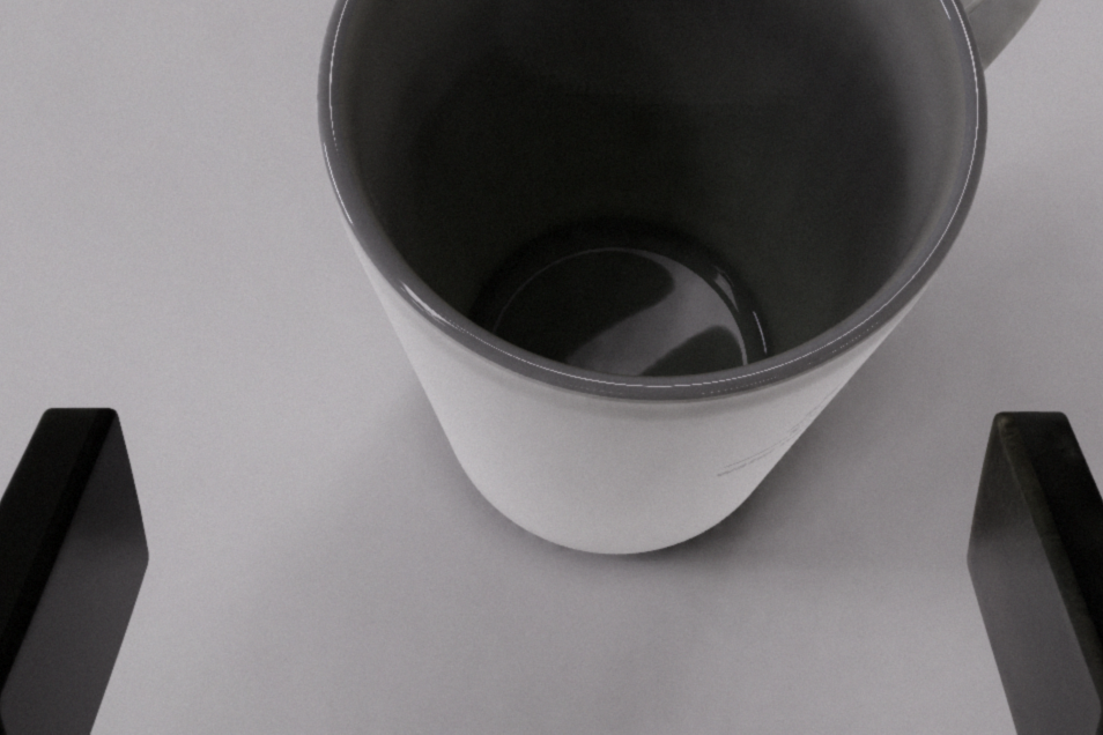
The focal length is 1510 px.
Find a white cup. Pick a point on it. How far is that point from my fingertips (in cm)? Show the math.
Where the fingertips would meet: at (561, 392), depth ≈ 16.5 cm
White cup: at (568, 101), depth ≈ 26.3 cm
Forward = object depth − fingertip depth = 26.3 − 16.5 = 9.8 cm
Right of the fingertips ≈ -0.1 cm
Down from the fingertips ≈ -3.7 cm
Total distance = √(forward² + right² + down²) = √(9.8² + (-0.1)² + (-3.7)²) = 10.5 cm
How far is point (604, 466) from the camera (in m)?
0.207
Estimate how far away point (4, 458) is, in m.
0.297
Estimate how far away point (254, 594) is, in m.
0.286
